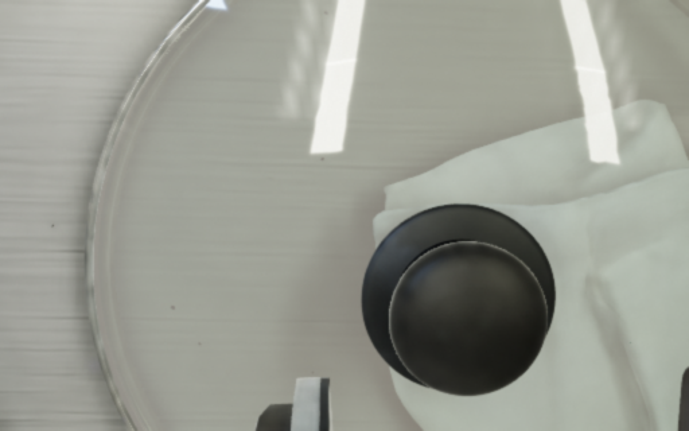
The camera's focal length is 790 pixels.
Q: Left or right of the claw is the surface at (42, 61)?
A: Left, as far as I can tell.
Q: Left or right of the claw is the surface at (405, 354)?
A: Left, as far as I can tell.
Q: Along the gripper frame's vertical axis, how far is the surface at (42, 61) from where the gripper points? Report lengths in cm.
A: You'd move 6.7 centimetres up.
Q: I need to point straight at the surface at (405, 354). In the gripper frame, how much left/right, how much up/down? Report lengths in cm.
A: Move 1.4 centimetres left and 1.3 centimetres down.
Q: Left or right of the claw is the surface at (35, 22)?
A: Left, as far as I can tell.
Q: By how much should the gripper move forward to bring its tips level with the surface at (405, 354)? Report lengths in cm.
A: I'd say 5.5 centimetres.
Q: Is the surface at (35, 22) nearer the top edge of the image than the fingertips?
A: Yes.
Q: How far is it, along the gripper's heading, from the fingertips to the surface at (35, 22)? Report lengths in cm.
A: 11.4 centimetres.
